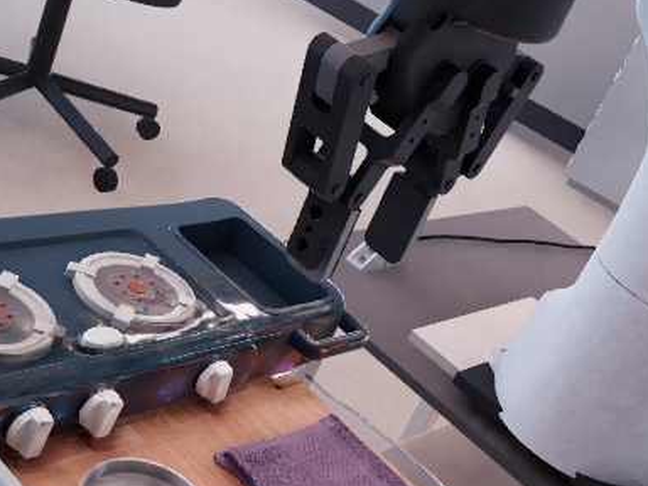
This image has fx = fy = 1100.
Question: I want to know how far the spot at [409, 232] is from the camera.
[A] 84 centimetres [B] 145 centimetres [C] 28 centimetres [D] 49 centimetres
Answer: [D] 49 centimetres

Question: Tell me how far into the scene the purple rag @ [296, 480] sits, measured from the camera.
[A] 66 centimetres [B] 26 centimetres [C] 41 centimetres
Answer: [A] 66 centimetres

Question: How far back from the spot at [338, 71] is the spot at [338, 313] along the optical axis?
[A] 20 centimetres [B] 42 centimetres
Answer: [B] 42 centimetres

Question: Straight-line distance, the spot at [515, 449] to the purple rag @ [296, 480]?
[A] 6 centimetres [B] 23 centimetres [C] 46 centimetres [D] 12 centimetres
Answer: [B] 23 centimetres

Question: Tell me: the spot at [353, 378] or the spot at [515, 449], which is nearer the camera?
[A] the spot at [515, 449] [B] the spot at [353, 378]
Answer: [A] the spot at [515, 449]

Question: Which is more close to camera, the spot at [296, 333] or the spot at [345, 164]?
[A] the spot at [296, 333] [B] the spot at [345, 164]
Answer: [B] the spot at [345, 164]

